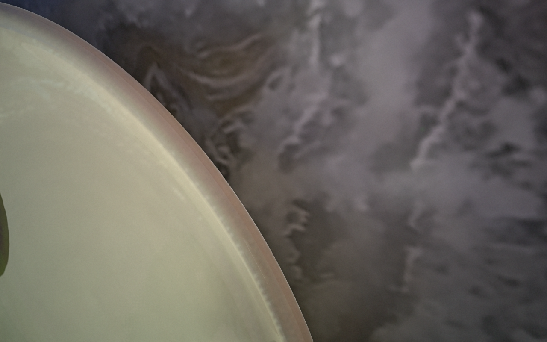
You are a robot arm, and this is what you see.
If you stretched a string from the spot at pixel (128, 19) straight to the spot at pixel (348, 57), how long would it be? (in mm) Leave out the unit. -> 47
The spot at pixel (128, 19) — depth? (in mm) Leave out the unit. -> 101
Please determine how far apart the spot at pixel (239, 52) and the spot at pixel (412, 25) are. (in mm) Leave out the unit. -> 30
Which one is closer up, the spot at pixel (341, 312) or the spot at pixel (412, 25)? -> spot at pixel (412, 25)
